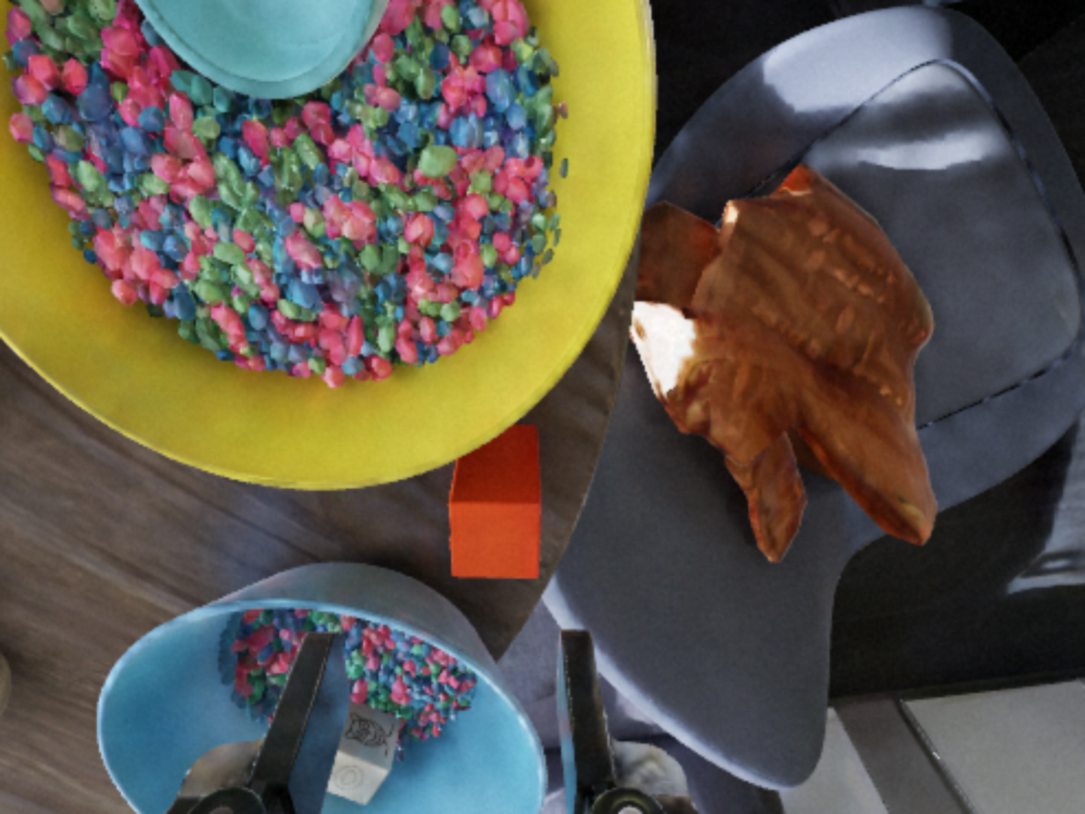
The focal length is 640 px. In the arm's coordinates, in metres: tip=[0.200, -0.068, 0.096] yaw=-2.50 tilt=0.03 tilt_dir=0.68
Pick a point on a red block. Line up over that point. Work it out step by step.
Red block: at (505, 526)
Where the gripper would land: (468, 508)
Offset right in the image: about 0.012 m
Offset up in the image: about -0.006 m
Image right, in the arm's axes = (cos(yaw), sin(yaw)) = (cos(-2.50), sin(-2.50)) = (-0.801, -0.598)
Image up, in the arm's axes = (-sin(yaw), cos(yaw)) = (0.598, -0.801)
Move = offset right * image right + offset up * image up = 0.012 * (-0.801, -0.598) + (-0.006) * (0.598, -0.801) = (-0.013, -0.002) m
New position = tip + move = (0.200, -0.068) + (-0.013, -0.002) = (0.187, -0.070) m
Length of the move = sqrt((-0.013)^2 + (-0.002)^2) = 0.013 m
Lined up before moving (within 0.02 m)? 0.013 < 0.02, so yes
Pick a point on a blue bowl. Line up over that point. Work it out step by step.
Blue bowl: at (159, 685)
Where the gripper would land: (468, 508)
Offset right in the image: about -0.129 m
Offset up in the image: about -0.098 m
Image right, in the arm's axes = (cos(yaw), sin(yaw)) = (cos(-2.50), sin(-2.50)) = (-0.801, -0.598)
Image up, in the arm's axes = (-sin(yaw), cos(yaw)) = (0.598, -0.801)
Move = offset right * image right + offset up * image up = -0.129 * (-0.801, -0.598) + (-0.098) * (0.598, -0.801) = (0.045, 0.156) m
New position = tip + move = (0.200, -0.068) + (0.045, 0.156) = (0.245, 0.088) m
Length of the move = sqrt(0.045^2 + 0.156^2) = 0.162 m
Lined up before moving (within 0.02 m)? 0.162 >= 0.02, so no
